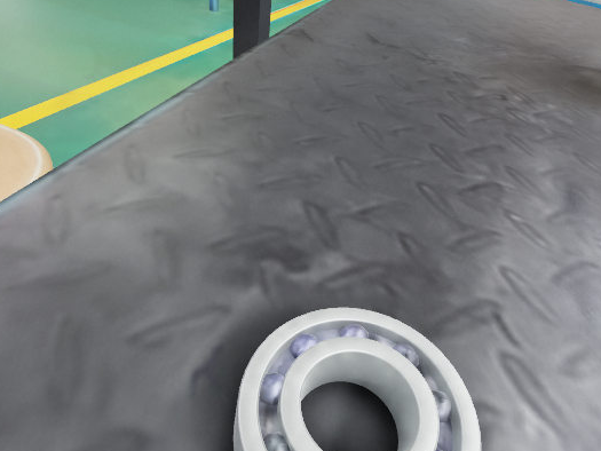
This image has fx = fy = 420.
Q: What's the distance to the surface at 595,335 from the camera position? In inches, please. Roughly is fine. Tell me briefly.
A: About 5 inches.
Q: Estimate how far from the lens the surface at 271,110 is. In inches, please. Roughly is fine. Tell me briefly.
A: About 9 inches.
Q: How far apart, point to point, are the surface at 562,424 and the surface at 119,273? In inches, please. Roughly is fine. Tell me briefly.
A: It's about 5 inches.
Q: What distance separates the surface at 440,293 from the surface at 197,187? In inches, please. Roughly is fine. Tell me briefly.
A: Looks like 4 inches.
Q: Determine the distance from the surface at 271,110 to the surface at 595,335. In inches, please. Roughly is fine. Tell me briefly.
A: Close to 7 inches.
Q: Relative to the camera, is the surface at 440,293 farther off than the surface at 314,140?
A: No.
Q: What's the z-distance of the surface at 119,273 from the camera? In inches, please. Roughly is fine. Tell me briefly.
A: Roughly 5 inches from the viewpoint.
